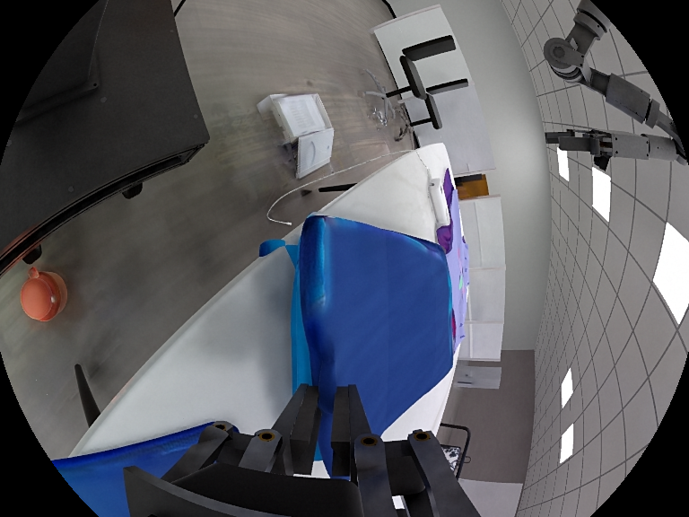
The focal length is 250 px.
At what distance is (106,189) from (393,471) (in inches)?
22.31

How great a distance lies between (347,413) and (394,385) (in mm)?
171

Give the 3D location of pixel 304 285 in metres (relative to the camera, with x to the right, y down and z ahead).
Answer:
(-0.024, 0.016, 0.143)

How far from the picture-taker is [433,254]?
35.8 cm

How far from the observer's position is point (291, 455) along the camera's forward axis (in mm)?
75

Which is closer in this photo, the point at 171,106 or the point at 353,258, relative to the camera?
the point at 353,258

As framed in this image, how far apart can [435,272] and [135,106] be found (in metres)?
0.580

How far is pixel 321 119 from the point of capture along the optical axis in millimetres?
1275

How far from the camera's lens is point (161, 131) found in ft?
1.010

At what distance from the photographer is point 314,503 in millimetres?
18

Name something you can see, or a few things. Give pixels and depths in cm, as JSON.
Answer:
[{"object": "white power bank", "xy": [440, 213], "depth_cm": 59.9}, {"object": "white box", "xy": [296, 127], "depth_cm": 110.3}]

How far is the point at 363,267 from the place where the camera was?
19.7cm

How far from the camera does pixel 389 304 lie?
0.801 ft

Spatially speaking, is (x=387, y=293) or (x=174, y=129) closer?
(x=387, y=293)

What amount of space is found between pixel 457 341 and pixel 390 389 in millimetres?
745

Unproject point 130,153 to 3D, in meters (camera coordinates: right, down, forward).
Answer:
(-0.348, -0.171, 0.265)

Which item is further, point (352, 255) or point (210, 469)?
point (352, 255)

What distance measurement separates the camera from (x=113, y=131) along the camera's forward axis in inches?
9.12
